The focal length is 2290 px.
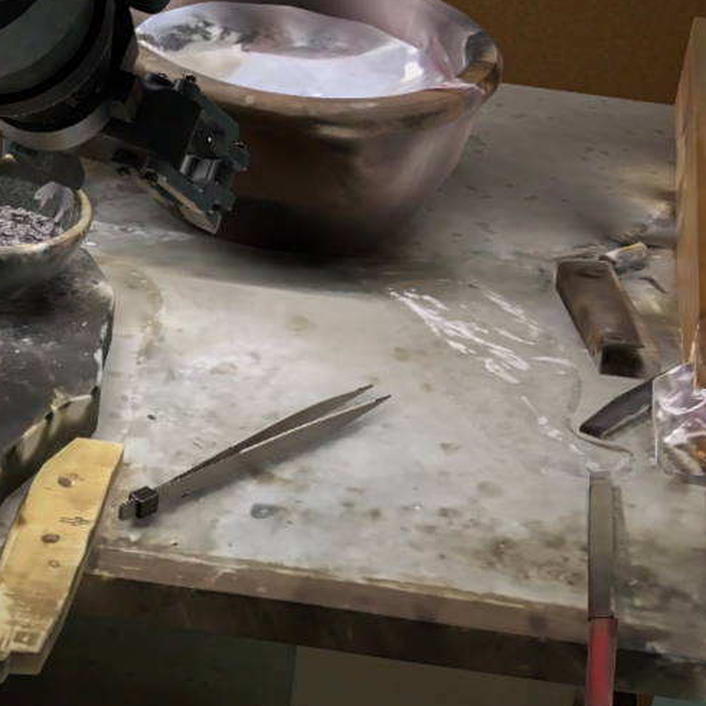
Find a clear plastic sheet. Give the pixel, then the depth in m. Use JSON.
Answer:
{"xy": [529, 419], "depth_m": 1.107}

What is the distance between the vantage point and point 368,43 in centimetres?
132.0

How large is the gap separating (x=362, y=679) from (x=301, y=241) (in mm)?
255

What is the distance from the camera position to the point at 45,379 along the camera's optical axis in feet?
3.413

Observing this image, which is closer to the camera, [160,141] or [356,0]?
[160,141]

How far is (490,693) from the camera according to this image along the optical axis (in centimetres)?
111.5

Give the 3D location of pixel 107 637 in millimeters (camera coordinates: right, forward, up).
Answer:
(-119, 1109, -138)

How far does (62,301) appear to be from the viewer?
3.625 feet

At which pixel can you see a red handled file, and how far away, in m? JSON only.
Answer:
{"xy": [602, 615], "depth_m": 0.979}

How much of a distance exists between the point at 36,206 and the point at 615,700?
37.2 cm

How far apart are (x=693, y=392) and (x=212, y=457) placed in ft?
0.787

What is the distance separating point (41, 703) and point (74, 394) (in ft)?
0.489

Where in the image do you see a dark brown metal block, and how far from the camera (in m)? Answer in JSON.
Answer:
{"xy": [594, 316], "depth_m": 1.185}

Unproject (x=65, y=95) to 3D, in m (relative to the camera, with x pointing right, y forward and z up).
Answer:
(-0.095, 0.754, 0.085)

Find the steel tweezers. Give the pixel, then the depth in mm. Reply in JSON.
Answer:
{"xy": [257, 451], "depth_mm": 1045}

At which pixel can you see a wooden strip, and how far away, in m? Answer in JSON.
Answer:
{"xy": [30, 613], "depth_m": 0.927}

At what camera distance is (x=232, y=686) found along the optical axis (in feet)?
3.583

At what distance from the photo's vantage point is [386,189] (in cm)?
121.0

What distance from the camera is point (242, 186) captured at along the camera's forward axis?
1.196 meters

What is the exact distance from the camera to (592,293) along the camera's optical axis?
3.967ft

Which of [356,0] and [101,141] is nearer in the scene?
[101,141]

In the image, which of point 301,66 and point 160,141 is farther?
point 301,66
